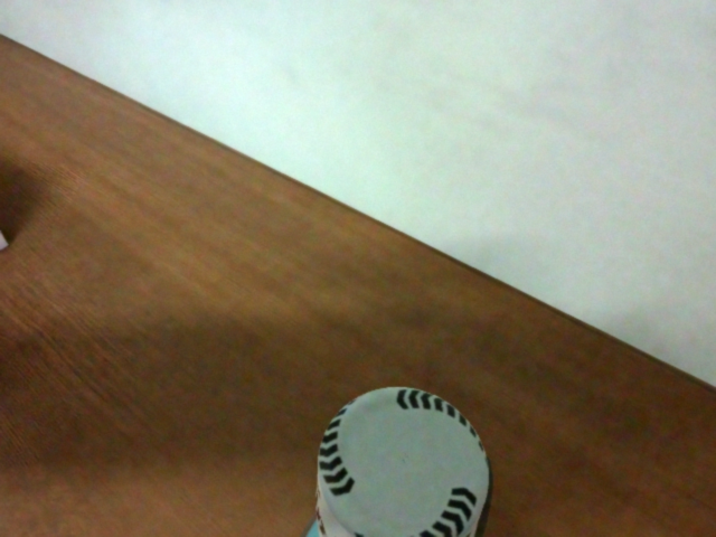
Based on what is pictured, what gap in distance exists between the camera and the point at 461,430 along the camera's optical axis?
0.10m

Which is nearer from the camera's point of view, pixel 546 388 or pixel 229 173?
pixel 546 388

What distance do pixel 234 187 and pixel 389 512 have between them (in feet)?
1.31

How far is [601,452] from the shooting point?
276 millimetres

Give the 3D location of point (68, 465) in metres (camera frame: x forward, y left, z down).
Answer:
(0.265, 0.152, 0.104)

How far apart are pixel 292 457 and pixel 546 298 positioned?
0.663ft

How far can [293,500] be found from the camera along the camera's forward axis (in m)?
0.26

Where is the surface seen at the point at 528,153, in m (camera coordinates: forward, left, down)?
(0.301, -0.102, -0.068)

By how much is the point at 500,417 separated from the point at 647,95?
18.5 cm

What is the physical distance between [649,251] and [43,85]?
2.116 ft

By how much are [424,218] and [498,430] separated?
165 mm

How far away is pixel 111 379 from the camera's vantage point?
304 mm

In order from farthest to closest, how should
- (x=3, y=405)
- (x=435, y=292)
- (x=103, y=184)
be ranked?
1. (x=103, y=184)
2. (x=435, y=292)
3. (x=3, y=405)

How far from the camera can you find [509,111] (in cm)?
29.4

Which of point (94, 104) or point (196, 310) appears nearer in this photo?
point (196, 310)

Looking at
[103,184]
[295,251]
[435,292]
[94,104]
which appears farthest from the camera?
[94,104]

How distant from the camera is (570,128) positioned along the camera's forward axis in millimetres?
277

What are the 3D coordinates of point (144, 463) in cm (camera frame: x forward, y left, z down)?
(26.7, 11.3, 10.3)

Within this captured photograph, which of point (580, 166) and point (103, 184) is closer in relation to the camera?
point (580, 166)

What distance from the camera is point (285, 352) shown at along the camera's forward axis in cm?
32.0

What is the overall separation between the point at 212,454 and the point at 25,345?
0.496ft

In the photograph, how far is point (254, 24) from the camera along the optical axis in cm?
38.5

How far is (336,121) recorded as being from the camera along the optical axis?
0.39 meters
